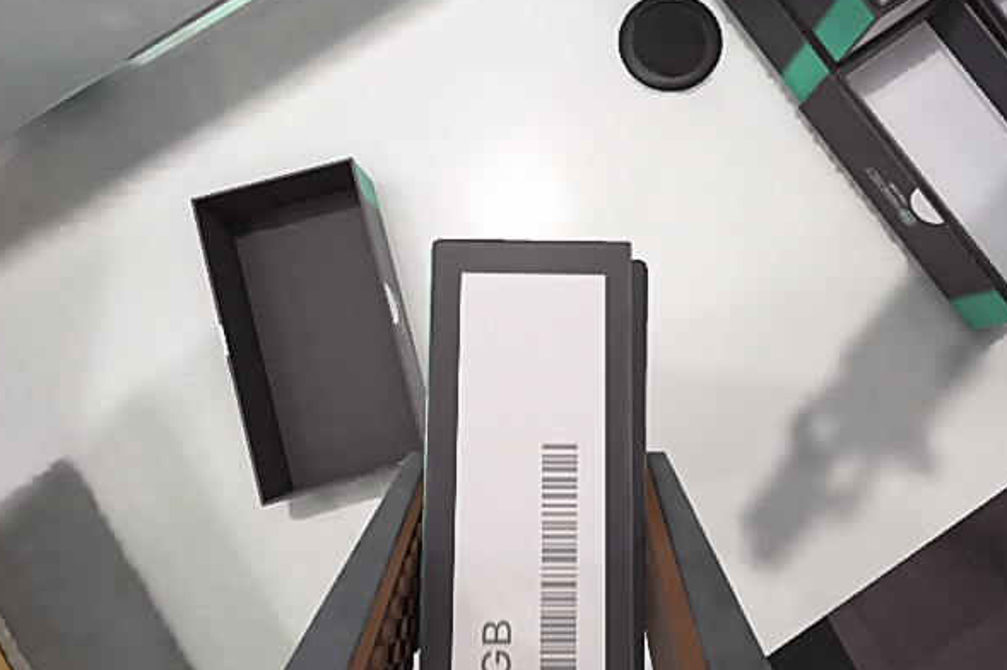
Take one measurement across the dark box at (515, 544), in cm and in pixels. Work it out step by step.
True span ≈ 3.7 cm
Opposite edges: (422, 544), (632, 544)
Span in the image = 632 - 422 = 210 px
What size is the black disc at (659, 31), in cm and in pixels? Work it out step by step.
True span ≈ 7.5 cm
Opposite edges: (634, 6), (706, 78)
Span in the image = √((706 - 634)² + (78 - 6)²) = 102 px
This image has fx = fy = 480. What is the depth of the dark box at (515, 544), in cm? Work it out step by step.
Depth = focal length × true span / span in the image = 480 × 3.7 / 210 = 8.5 cm
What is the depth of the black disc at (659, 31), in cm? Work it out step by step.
Depth = focal length × true span / span in the image = 480 × 7.5 / 102 = 35.3 cm
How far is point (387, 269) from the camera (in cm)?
32.0
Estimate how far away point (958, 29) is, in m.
0.327
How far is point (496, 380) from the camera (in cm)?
8.7
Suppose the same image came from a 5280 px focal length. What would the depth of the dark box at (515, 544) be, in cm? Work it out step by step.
Depth = focal length × true span / span in the image = 5280 × 3.7 / 210 = 93.0 cm
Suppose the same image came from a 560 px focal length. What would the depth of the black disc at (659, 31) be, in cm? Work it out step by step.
Depth = focal length × true span / span in the image = 560 × 7.5 / 102 = 41.2 cm
